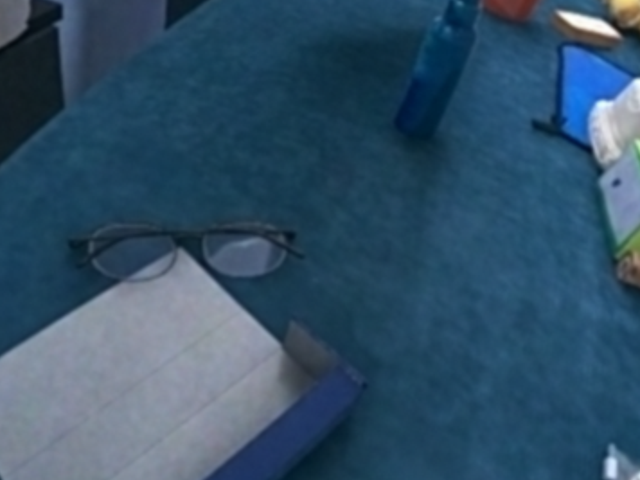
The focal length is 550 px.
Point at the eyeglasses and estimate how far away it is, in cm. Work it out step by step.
Location: (148, 261)
Opposite edges: (88, 251), (302, 251)
Size in the image = 302 − 88 = 214 px
True size ≈ 12.4 cm
Depth = focal length × true size ÷ size in the image = 550 × 12.4 ÷ 214 = 31.9 cm
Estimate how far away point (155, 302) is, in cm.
28.6
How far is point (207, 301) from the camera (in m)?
0.295
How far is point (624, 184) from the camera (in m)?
0.417
